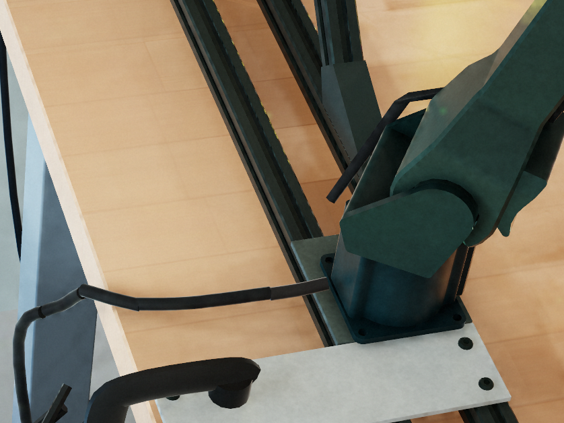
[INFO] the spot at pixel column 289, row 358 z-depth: 105.5 cm
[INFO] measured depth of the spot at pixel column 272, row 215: 115.4 cm
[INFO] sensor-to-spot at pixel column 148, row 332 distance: 108.7 cm
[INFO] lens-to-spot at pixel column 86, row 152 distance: 118.2 cm
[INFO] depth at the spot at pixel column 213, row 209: 116.2 cm
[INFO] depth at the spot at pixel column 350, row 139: 117.2 cm
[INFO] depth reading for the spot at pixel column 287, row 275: 113.1 cm
